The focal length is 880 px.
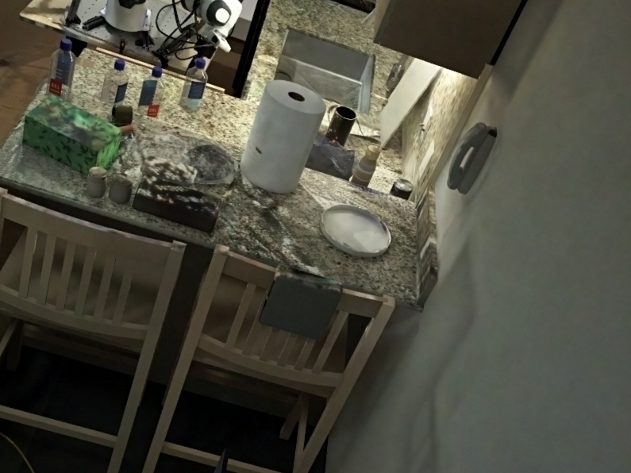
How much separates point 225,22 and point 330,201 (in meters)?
0.924

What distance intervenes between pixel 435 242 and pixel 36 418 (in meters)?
1.253

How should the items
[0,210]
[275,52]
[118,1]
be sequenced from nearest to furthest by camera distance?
[0,210], [118,1], [275,52]

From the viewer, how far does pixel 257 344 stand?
2.505 metres

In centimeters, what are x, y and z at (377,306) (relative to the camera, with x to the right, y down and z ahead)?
(15.5, 17.5, 218.9)

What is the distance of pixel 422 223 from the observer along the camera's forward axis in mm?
2574

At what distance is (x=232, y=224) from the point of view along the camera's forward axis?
237.4 cm

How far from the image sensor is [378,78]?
356.8cm

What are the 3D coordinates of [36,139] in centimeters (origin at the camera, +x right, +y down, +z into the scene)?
(-73.4, -25.6, 232.6)

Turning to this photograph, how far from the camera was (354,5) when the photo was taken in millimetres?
4012

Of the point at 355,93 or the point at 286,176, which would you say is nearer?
the point at 286,176

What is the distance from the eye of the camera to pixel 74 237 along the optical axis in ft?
6.778

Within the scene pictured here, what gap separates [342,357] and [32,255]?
93.6 centimetres

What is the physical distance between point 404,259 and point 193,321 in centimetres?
63.3

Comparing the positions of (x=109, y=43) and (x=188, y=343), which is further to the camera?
(x=109, y=43)

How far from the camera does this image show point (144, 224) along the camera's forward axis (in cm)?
227.0

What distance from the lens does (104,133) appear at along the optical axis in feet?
7.692
